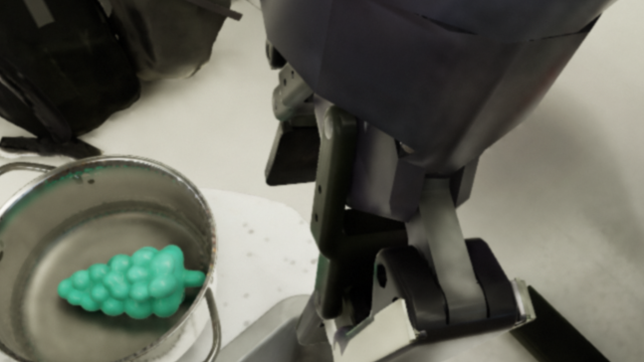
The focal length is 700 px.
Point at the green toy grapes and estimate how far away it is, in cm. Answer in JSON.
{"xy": [160, 287], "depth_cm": 40.6}
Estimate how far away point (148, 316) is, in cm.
43.2
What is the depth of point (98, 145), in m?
1.149
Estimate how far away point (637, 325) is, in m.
1.057
